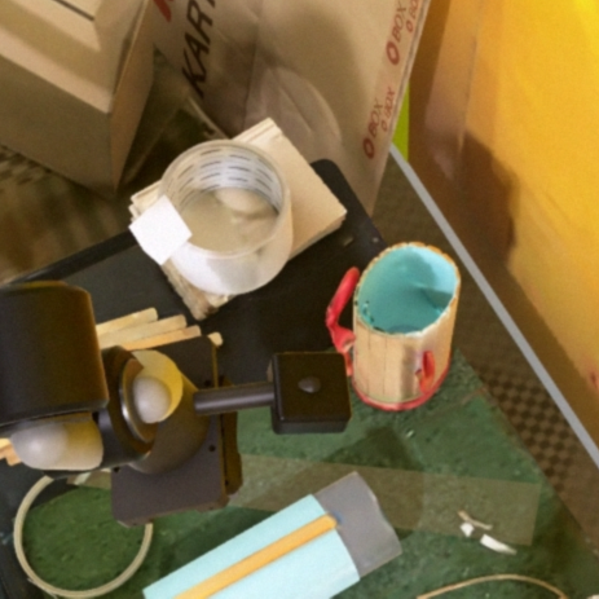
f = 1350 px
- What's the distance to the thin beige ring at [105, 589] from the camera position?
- 92.4 centimetres
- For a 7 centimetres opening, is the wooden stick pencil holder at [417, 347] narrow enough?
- No
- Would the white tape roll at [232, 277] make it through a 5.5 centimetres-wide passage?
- No
